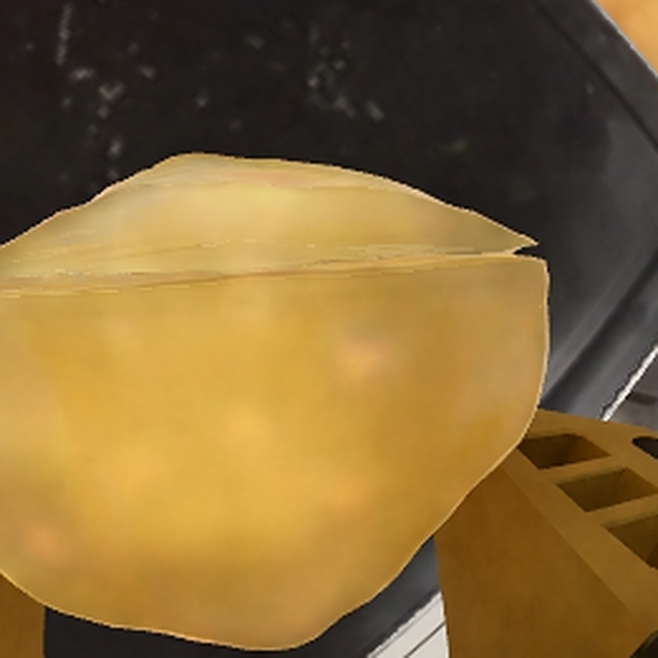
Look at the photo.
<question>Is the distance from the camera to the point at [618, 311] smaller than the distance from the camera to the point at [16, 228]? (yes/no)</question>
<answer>No.</answer>
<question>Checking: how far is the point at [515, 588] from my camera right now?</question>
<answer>The camera is 2.6 inches from the point at [515, 588].</answer>
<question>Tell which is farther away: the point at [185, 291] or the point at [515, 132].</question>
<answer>the point at [515, 132]</answer>
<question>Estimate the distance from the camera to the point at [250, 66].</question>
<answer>Approximately 5.7 inches.</answer>
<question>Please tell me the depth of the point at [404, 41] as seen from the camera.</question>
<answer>It's about 5.9 inches away.</answer>
